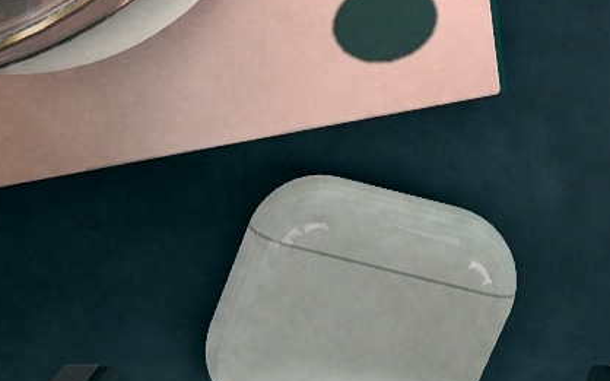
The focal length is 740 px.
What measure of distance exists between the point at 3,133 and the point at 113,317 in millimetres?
49

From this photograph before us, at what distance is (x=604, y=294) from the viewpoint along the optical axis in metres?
0.157

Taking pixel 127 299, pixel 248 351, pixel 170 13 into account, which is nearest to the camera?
pixel 170 13

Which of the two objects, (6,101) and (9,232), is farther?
(9,232)

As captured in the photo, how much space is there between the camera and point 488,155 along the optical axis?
0.502ft

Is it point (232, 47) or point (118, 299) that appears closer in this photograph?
point (232, 47)

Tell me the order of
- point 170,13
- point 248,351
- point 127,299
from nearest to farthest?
point 170,13 → point 248,351 → point 127,299

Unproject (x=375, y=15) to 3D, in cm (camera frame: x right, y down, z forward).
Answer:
(1.2, -2.9, 12.6)

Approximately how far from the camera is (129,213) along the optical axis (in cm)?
15.6

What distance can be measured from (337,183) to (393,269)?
19 millimetres

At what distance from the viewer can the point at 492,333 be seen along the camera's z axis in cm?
13.8

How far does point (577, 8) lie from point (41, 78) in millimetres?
103

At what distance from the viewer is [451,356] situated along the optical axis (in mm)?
137

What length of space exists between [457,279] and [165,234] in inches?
2.43

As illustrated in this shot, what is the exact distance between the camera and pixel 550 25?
14.9 cm

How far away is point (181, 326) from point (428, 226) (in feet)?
0.195

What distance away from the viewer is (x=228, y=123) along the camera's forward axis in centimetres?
12.9

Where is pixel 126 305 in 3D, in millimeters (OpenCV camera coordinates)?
(-39, 25, 159)

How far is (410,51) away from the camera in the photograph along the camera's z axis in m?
0.127

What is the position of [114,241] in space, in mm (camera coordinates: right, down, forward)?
(-40, 11, 157)

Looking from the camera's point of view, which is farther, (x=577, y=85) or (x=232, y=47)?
(x=577, y=85)

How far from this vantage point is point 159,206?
0.155 metres

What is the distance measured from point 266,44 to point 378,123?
35mm
